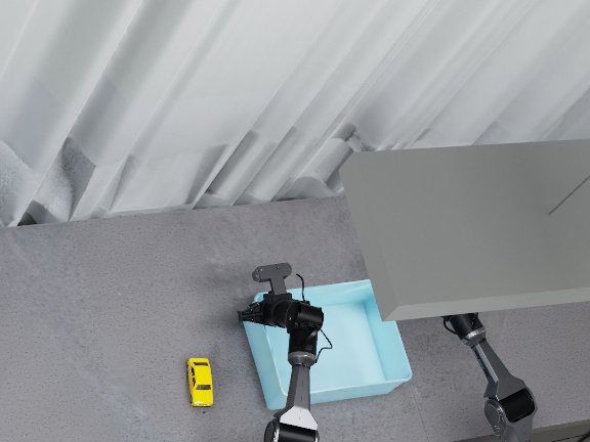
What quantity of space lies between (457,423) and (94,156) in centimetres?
102.9

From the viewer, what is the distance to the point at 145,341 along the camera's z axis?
4.021m

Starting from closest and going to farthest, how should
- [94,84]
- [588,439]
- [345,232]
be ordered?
[94,84], [345,232], [588,439]

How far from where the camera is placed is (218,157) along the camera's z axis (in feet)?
13.248

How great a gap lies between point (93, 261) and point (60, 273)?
8.1 centimetres

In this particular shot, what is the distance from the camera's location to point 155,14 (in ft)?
11.357

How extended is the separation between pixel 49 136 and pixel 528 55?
102.9 cm

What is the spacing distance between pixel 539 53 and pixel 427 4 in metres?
0.361

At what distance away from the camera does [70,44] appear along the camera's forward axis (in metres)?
3.479

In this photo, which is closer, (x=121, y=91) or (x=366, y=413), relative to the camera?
(x=121, y=91)

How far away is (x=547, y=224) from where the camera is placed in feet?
7.846

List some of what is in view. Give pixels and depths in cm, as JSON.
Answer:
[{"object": "yellow toy car", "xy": [198, 385], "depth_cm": 398.0}]

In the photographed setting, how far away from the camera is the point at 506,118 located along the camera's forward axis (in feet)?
14.316

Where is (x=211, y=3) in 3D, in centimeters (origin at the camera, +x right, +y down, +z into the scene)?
(-14.8, -38.7, 338.0)

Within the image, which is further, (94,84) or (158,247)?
(158,247)

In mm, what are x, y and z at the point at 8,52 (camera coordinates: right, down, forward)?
(-520, -306, 3460)

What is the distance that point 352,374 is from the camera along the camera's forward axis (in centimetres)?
417.0

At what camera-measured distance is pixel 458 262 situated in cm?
231.4
